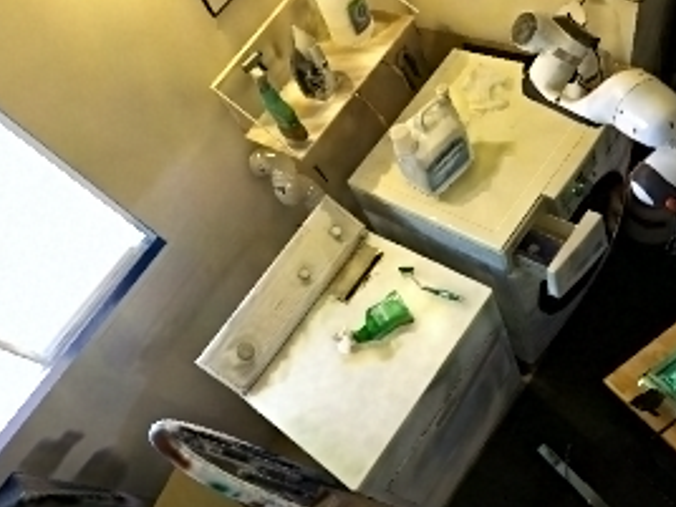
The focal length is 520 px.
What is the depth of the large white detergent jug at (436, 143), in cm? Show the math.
Real span ≈ 24.9 cm
Endpoints: (403, 177), (459, 121)
Span in pixels = √((459 - 403)² + (177 - 121)²) = 79 px
Depth = focal length × real span / span in pixels = 520 × 24.9 / 79 = 163.9 cm
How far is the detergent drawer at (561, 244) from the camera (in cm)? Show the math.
Real span ≈ 23.8 cm
Endpoints: (537, 276), (589, 209)
Span in pixels = √((589 - 537)² + (276 - 209)²) = 85 px
Depth = focal length × real span / span in pixels = 520 × 23.8 / 85 = 145.6 cm
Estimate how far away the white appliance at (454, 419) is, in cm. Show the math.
Real span ≈ 64.1 cm
Endpoints: (403, 496), (504, 345)
Span in pixels = √((504 - 403)² + (496 - 345)²) = 182 px
Depth = focal length × real span / span in pixels = 520 × 64.1 / 182 = 183.1 cm
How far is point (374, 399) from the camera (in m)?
1.567
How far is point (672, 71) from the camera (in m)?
1.882
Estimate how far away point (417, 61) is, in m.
2.254
